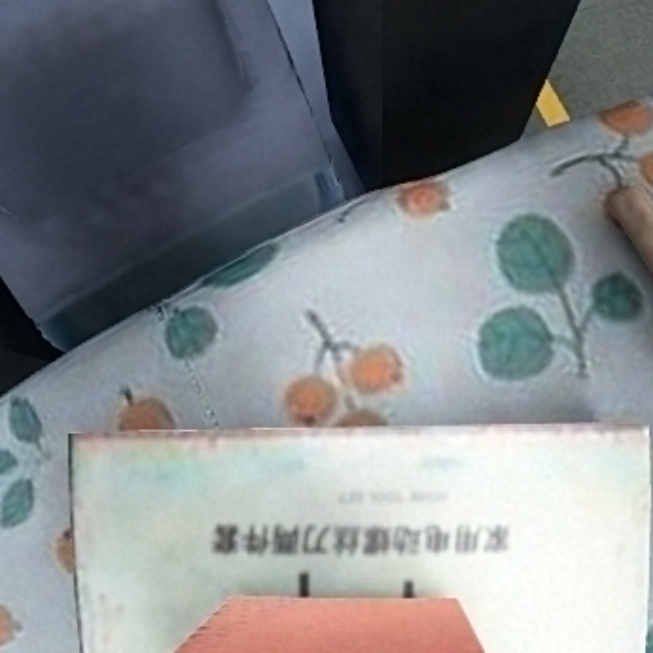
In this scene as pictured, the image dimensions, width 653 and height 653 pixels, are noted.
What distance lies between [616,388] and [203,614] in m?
0.184

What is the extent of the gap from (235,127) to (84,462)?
327 mm

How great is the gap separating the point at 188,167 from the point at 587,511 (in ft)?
1.289

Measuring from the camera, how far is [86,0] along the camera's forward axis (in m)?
0.306

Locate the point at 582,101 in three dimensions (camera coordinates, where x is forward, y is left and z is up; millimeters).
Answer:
(1066, -446, 419)

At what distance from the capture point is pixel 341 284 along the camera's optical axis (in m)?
0.268

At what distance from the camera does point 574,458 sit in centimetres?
19.7

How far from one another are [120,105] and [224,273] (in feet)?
0.616

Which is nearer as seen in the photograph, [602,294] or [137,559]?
[137,559]

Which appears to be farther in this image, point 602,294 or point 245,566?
point 602,294

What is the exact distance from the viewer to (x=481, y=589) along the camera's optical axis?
19.2cm

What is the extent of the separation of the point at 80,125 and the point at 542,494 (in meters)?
0.350

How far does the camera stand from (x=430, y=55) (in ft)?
1.269

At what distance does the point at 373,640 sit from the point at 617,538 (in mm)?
104

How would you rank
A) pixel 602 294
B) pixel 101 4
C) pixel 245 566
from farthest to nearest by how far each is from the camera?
pixel 101 4, pixel 602 294, pixel 245 566

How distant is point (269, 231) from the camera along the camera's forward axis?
524 millimetres

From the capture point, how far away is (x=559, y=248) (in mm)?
263

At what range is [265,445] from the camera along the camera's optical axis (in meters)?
0.207

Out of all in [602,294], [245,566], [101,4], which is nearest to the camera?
[245,566]

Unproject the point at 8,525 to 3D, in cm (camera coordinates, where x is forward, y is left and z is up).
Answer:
(26.2, 14.6, -8.5)

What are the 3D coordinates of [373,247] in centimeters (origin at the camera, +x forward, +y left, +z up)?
(27.0, -1.9, 3.3)

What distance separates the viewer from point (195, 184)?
493 millimetres
